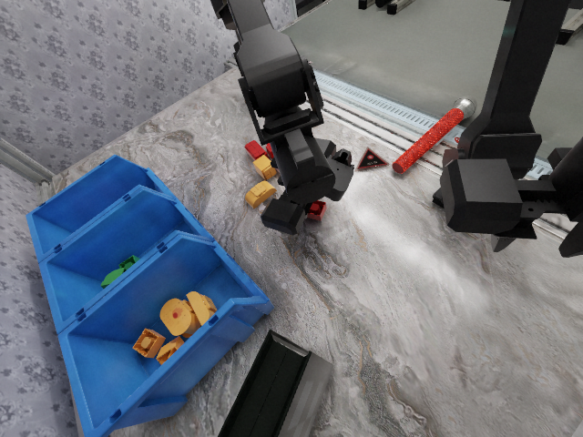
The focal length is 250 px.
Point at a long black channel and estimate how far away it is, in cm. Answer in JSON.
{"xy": [279, 397], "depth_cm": 19.8}
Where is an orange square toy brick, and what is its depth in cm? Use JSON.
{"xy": [146, 347], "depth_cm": 39.2}
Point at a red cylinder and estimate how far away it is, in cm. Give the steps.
Location: (463, 110)
Endpoints: (398, 172), (474, 97)
Apparent span = sqrt((474 - 398)**2 + (172 - 97)**2) = 107 px
Actual span ~ 22.4 cm
Depth = focal length * actual span / apparent span = 250 * 22.4 / 107 = 52.3 cm
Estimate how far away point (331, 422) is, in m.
0.32
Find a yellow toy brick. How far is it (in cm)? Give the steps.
Location: (258, 192)
Endpoints: (247, 202), (270, 184)
Apparent span = sqrt((270 - 247)**2 + (202 - 184)**2) = 29 px
Actual span ~ 6.1 cm
Depth = focal length * actual span / apparent span = 250 * 6.1 / 29 = 52.6 cm
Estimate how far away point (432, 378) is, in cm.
32.2
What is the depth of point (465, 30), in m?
0.71
